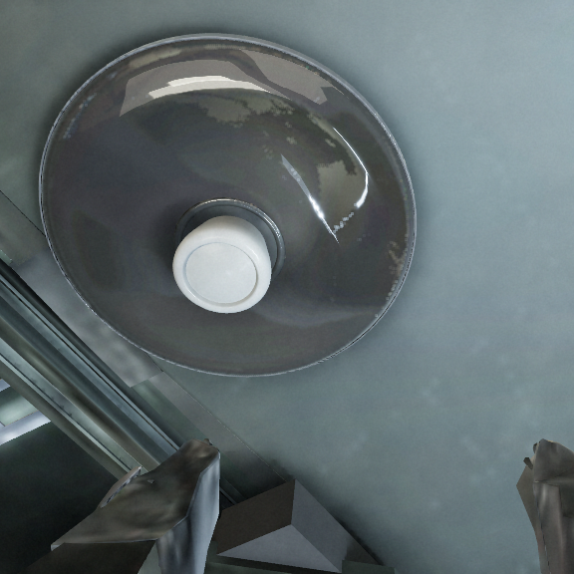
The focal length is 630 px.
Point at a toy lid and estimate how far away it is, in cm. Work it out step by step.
Position in the image: (218, 225)
Endpoints: (38, 204), (415, 204)
Apparent size = 415 − 38 = 377 px
Real size ≈ 11.1 cm
Distance = focal length × real size ÷ apparent size = 630 × 11.1 ÷ 377 = 18.5 cm
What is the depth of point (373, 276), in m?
0.195
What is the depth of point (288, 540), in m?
0.234
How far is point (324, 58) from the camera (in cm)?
17.6
